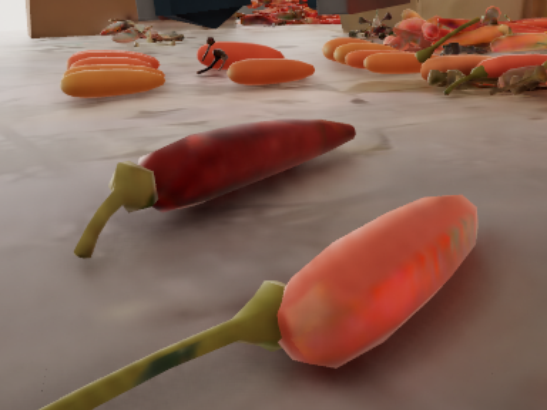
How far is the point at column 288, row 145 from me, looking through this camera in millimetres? 137
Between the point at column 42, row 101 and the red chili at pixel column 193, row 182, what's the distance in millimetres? 186
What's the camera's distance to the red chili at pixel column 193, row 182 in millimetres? 113
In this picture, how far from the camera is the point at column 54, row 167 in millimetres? 161
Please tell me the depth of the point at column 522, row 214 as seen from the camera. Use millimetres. 109
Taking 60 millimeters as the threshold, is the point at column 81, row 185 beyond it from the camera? Yes
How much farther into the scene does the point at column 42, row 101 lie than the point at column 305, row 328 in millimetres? 215
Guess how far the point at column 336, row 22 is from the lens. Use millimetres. 1029
